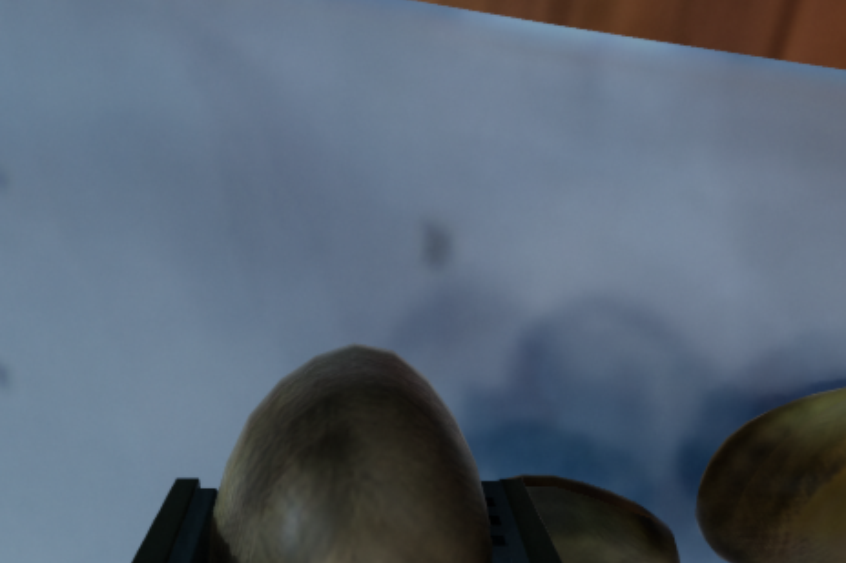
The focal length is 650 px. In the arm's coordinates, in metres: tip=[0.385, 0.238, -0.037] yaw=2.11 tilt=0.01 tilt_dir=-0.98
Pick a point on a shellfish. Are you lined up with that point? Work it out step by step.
Shellfish: pixel (823, 469)
Going straight down, the gripper lands at: (354, 386)
Offset right in the picture ~ 0.093 m
Offset up in the picture ~ -0.006 m
Picture right, in the arm's axes = (cos(yaw), sin(yaw)) = (cos(2.11), sin(2.11)) = (-0.513, 0.858)
Picture up, in the arm's axes = (-sin(yaw), cos(yaw)) = (-0.858, -0.513)
Move = offset right * picture right + offset up * picture up = 0.093 * (-0.513, 0.858) + (-0.006) * (-0.858, -0.513) = (-0.043, 0.083) m
Goal = tip + move = (0.385, 0.238) + (-0.043, 0.083) = (0.342, 0.321) m
Length of the move = sqrt((-0.043)**2 + 0.083**2) = 0.093 m
Lined up (within 0.02 m)? 0.093 >= 0.02, so no
